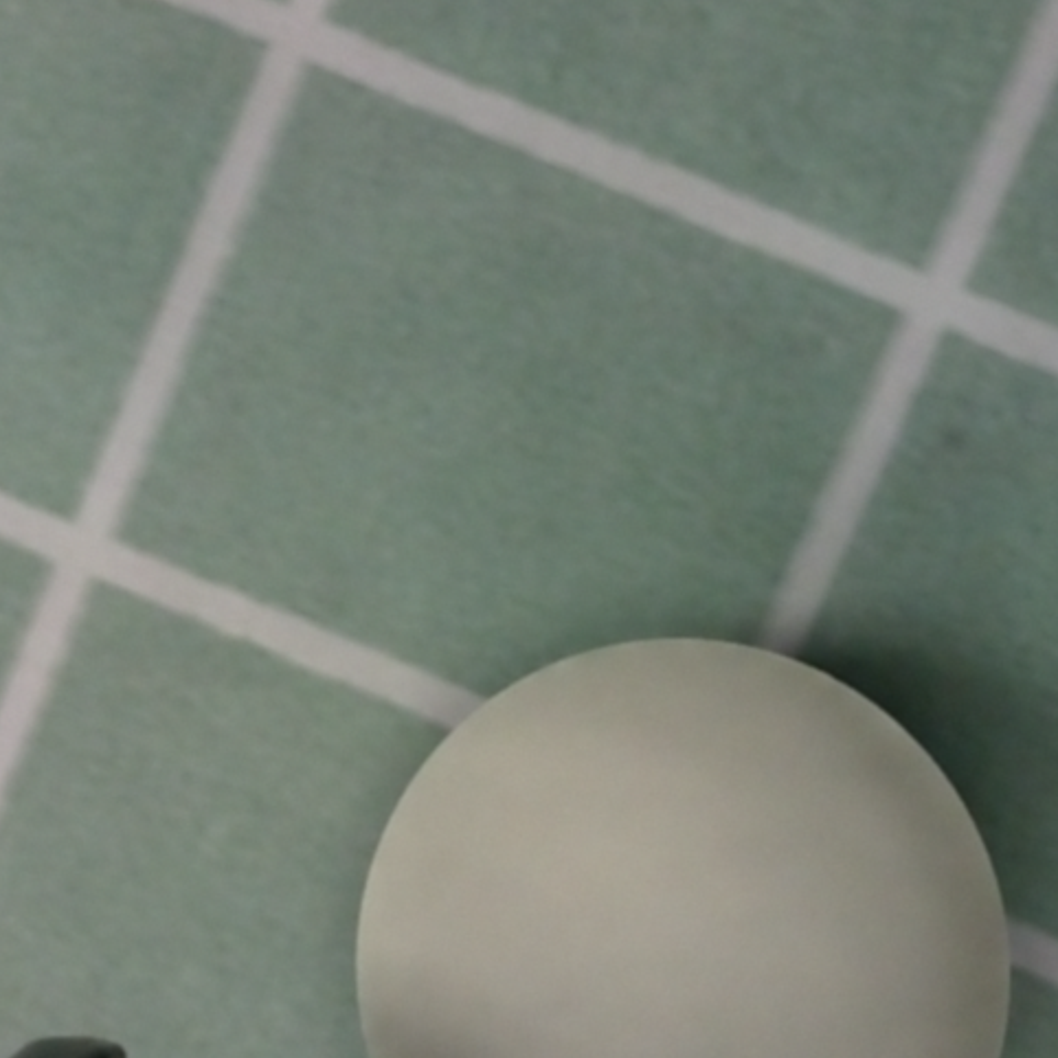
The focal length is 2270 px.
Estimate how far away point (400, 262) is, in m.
0.159
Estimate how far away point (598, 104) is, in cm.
15.8
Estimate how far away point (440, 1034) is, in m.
0.128
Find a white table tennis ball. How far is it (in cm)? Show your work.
Pixel: (655, 1041)
Endpoints: (358, 970), (1009, 970)
Size in the image = 1009 − 358 = 651 px
Physical size ≈ 3.8 cm
Distance = focal length × physical size / size in the image = 2270 × 3.8 / 651 = 13.3 cm
